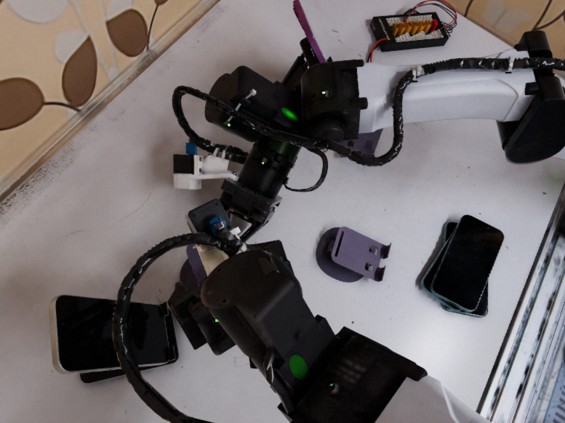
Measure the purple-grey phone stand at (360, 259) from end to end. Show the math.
True size: about 10.4 cm
Opposite edges: (317, 244), (385, 269)
Apparent size = sqrt((385 - 317)^2 + (269 - 244)^2) = 72 px
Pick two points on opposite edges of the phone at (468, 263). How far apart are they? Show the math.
True size: about 7.2 cm
Opposite edges: (444, 252), (490, 273)
Apparent size = sqrt((490 - 444)^2 + (273 - 252)^2) = 51 px
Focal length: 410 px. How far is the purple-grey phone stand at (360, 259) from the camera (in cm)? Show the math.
Depth = focal length * true size / apparent size = 410 * 10.4 / 72 = 59.2 cm
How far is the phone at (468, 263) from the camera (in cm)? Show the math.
Depth = focal length * true size / apparent size = 410 * 7.2 / 51 = 57.9 cm
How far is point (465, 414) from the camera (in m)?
0.23
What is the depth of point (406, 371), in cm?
25.5
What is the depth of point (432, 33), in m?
0.77
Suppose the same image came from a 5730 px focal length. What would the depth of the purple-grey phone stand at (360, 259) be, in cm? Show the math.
Depth = focal length * true size / apparent size = 5730 * 10.4 / 72 = 827.7 cm
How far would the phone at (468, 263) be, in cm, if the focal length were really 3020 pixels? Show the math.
Depth = focal length * true size / apparent size = 3020 * 7.2 / 51 = 426.4 cm
